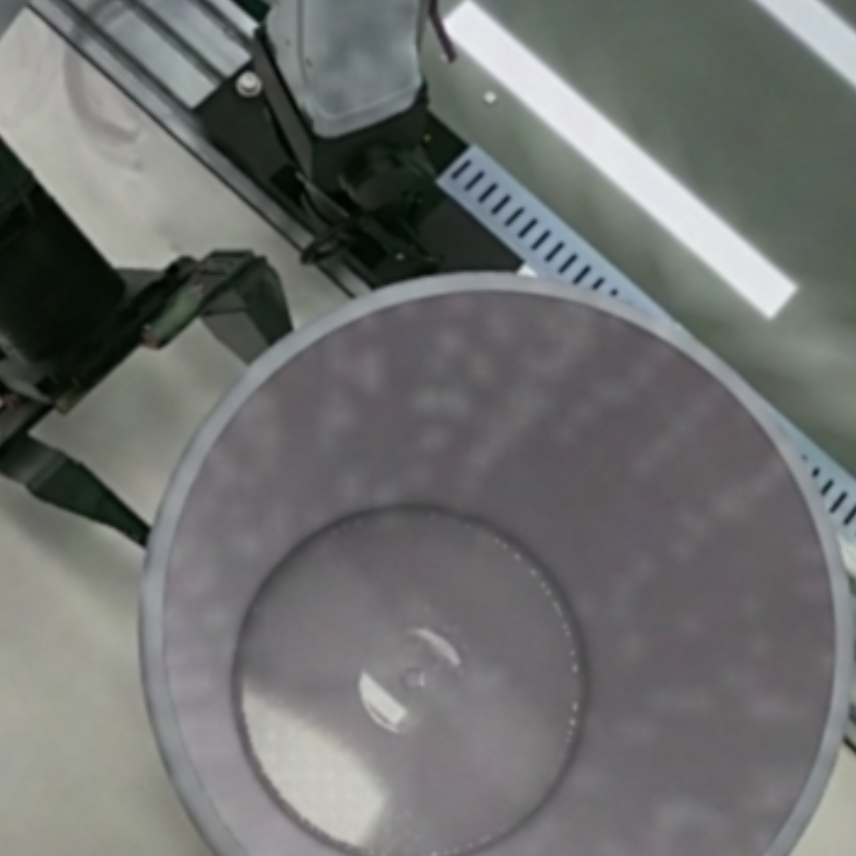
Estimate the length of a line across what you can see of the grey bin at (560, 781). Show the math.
Real size ≈ 24.8 cm
Opposite edges: (139, 638), (853, 638)
Size in pixels = 853 − 139 = 714 px
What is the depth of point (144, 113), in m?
0.756
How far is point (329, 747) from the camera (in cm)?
67.9
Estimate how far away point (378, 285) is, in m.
0.743
